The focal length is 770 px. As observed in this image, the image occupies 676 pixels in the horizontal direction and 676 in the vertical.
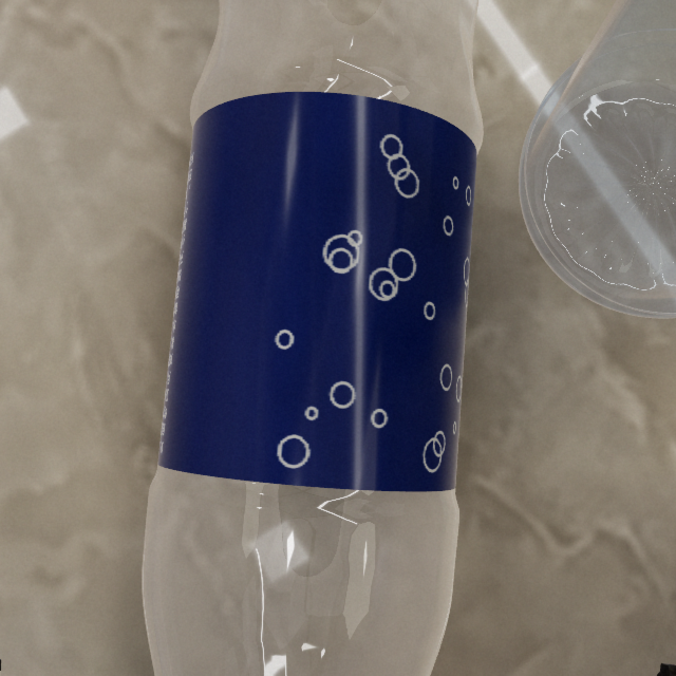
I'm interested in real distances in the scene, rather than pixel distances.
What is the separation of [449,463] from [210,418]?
0.04 meters

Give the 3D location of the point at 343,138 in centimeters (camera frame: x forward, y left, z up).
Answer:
(13.2, -0.1, 3.4)

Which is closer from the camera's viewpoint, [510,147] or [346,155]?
[346,155]

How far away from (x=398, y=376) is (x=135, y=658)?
10.2cm

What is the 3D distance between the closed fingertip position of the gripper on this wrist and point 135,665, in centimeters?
10.0

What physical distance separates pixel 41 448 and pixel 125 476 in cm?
2.1

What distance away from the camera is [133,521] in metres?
0.18

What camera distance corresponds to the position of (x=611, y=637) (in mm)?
180

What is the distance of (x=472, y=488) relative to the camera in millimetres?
184

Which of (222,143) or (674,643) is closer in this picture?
(222,143)

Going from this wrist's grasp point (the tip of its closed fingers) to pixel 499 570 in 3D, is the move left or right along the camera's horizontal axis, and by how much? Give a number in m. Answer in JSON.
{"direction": "right", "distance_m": 0.039}

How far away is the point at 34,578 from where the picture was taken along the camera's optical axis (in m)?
0.18

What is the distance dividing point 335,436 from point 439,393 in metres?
0.02

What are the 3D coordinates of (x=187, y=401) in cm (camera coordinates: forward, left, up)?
(13.7, 2.7, -1.1)

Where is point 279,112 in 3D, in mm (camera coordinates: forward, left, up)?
(134, 10, 39)

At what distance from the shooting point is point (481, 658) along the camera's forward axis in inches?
7.06

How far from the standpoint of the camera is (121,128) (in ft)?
0.64

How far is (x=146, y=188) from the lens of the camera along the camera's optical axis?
0.19m

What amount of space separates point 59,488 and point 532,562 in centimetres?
11.4

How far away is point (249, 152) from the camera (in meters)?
0.14

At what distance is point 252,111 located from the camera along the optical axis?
13.6 centimetres

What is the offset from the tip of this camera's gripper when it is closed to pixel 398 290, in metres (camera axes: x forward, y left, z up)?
(0.036, -0.012, 0.054)

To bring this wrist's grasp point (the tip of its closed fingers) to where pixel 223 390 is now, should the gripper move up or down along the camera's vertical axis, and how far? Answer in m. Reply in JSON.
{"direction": "up", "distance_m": 0.037}

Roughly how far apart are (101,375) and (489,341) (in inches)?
3.72

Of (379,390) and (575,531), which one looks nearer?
(379,390)
